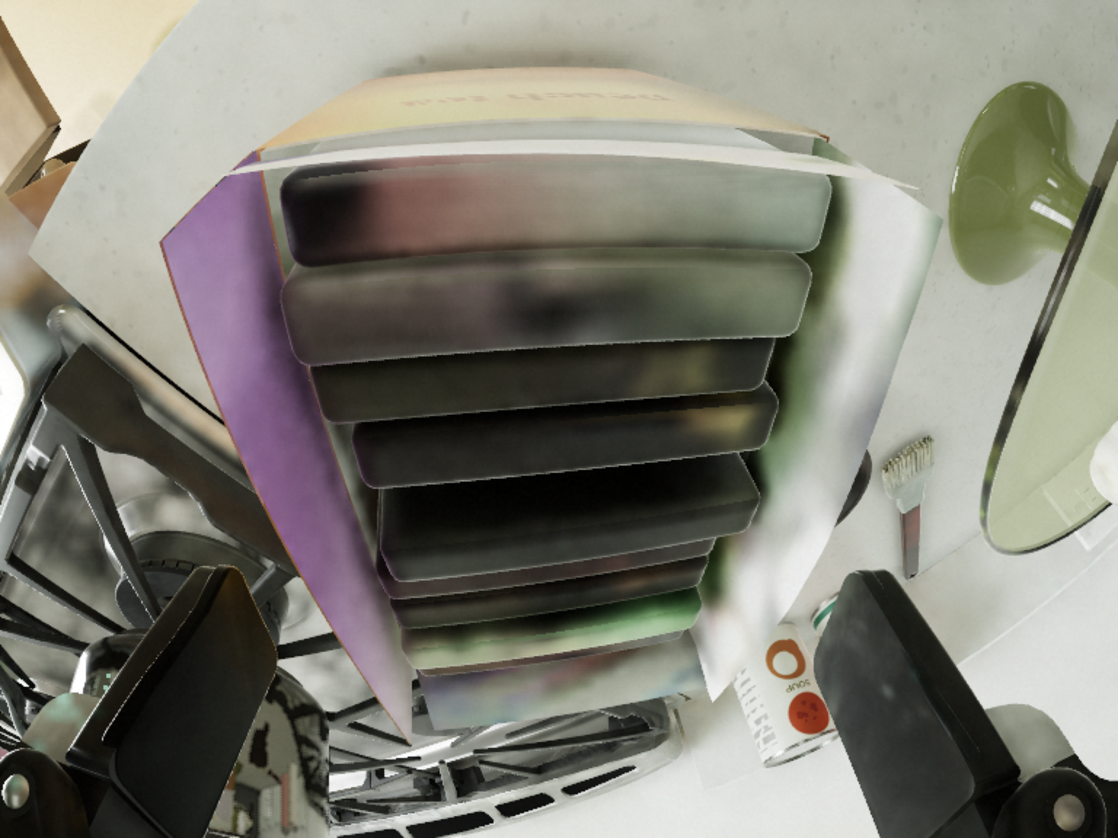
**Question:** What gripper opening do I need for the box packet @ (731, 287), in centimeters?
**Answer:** 1.3 centimeters.

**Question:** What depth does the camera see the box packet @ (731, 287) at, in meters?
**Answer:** 0.073 meters.

